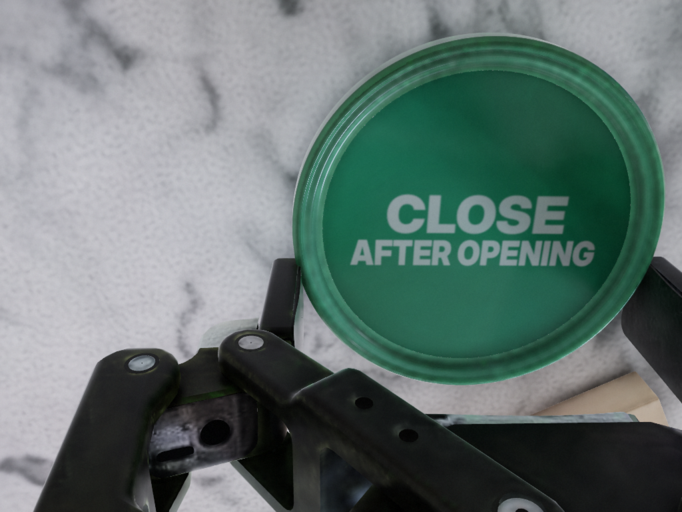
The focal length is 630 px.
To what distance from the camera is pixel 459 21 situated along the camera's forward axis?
160 mm

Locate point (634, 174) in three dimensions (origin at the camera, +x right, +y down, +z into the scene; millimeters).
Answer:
(67, -19, 142)

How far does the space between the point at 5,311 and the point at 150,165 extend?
0.065 m

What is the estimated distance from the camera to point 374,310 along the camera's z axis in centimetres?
15.6

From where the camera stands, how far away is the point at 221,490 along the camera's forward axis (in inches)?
8.51

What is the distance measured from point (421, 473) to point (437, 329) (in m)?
0.084

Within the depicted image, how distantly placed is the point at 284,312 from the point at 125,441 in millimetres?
46

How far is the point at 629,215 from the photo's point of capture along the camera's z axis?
147mm

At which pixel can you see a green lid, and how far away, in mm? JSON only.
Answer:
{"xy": [507, 167], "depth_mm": 142}

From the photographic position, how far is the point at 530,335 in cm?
16.0

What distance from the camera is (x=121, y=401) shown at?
0.318 ft

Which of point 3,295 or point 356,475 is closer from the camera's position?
point 356,475

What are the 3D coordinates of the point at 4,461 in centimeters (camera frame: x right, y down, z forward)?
(-11.2, 6.8, 20.8)

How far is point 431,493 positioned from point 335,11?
4.86 inches

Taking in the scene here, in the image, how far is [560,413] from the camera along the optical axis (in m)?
0.202

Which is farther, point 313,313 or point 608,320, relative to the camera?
point 313,313

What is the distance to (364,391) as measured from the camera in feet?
0.303

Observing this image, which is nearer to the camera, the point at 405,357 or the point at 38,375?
the point at 405,357
